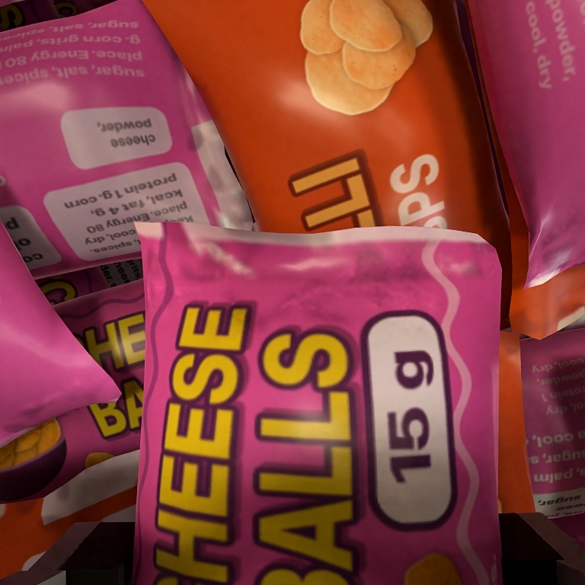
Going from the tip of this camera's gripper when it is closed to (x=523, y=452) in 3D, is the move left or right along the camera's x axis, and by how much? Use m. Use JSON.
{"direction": "right", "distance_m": 0.064}

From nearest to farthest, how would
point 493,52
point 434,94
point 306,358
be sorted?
point 306,358
point 493,52
point 434,94

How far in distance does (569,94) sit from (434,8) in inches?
2.06

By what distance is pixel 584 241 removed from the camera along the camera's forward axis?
0.10 meters

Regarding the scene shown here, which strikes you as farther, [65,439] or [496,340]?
[65,439]

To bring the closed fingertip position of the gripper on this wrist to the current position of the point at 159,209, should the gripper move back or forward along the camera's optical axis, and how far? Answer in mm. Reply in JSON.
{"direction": "forward", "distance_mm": 32}

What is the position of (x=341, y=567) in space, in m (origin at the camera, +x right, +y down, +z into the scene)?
(0.007, 0.040, 0.061)

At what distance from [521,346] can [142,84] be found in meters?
0.14

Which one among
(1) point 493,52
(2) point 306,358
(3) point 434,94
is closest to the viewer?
(2) point 306,358

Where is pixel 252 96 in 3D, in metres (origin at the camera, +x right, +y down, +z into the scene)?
(-0.010, -0.051, 0.110)

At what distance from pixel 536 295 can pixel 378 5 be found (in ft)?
0.31

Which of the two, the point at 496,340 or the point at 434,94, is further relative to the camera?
the point at 434,94

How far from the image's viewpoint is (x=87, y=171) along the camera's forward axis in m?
0.11

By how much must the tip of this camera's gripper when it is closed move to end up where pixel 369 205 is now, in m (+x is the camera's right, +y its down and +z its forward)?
(0.018, -0.075, 0.029)

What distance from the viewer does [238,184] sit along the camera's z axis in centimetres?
12.4

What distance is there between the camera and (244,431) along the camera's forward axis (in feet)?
0.21

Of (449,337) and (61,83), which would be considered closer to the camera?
(449,337)

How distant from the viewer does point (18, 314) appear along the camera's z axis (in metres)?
0.09

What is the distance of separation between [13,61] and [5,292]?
0.06 meters

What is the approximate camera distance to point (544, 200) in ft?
0.31

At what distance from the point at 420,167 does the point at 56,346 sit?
0.10 meters

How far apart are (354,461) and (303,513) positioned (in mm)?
11

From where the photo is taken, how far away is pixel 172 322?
0.08 meters

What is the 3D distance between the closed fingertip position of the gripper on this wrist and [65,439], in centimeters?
7.8

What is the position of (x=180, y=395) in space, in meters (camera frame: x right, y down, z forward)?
(-0.019, 0.017, 0.071)

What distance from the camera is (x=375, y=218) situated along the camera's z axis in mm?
115

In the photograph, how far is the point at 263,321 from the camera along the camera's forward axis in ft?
0.23
